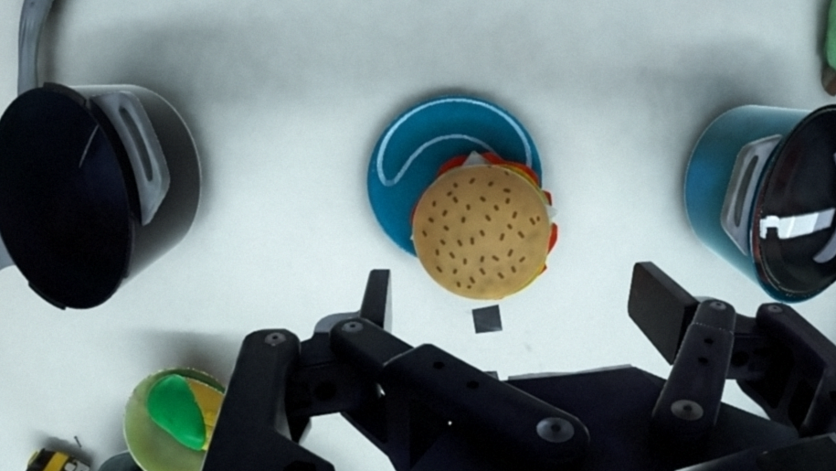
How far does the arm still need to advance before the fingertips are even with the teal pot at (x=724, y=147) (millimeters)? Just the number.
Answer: 72
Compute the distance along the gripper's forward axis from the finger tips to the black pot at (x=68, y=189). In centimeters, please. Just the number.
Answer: 9.3
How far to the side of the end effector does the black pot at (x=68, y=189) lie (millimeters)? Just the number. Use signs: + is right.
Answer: -261
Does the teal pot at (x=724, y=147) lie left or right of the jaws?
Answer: right
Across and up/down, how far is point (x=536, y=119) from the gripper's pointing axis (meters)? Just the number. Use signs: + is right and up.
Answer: [+0.038, +0.048]
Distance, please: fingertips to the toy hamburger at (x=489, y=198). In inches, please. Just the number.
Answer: 1.9
